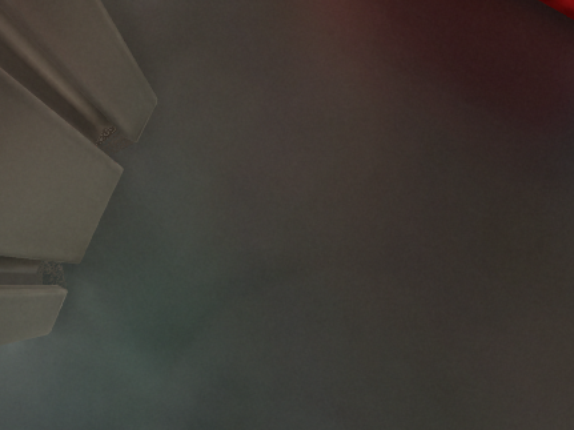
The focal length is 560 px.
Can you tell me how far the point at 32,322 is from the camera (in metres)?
0.14

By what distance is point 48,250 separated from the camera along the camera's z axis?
5.23 inches

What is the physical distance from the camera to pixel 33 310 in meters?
0.14

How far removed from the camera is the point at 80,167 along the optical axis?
13.2 centimetres

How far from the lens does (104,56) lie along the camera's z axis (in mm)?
117

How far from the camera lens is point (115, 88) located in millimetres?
131
